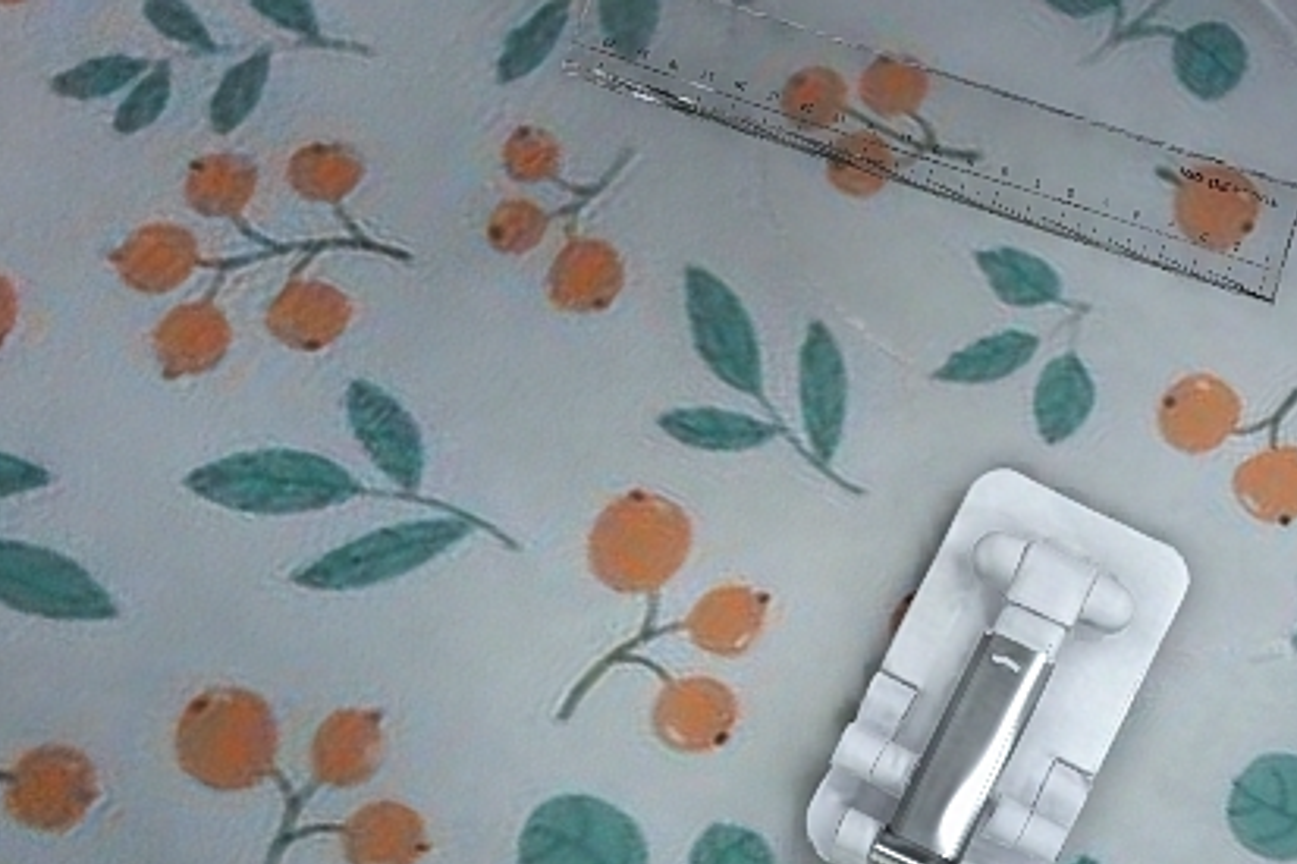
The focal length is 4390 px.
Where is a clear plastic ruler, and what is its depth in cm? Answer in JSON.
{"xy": [993, 168], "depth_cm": 124.8}
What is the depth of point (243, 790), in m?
1.18
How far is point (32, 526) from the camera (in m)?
1.20
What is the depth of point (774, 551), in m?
1.21
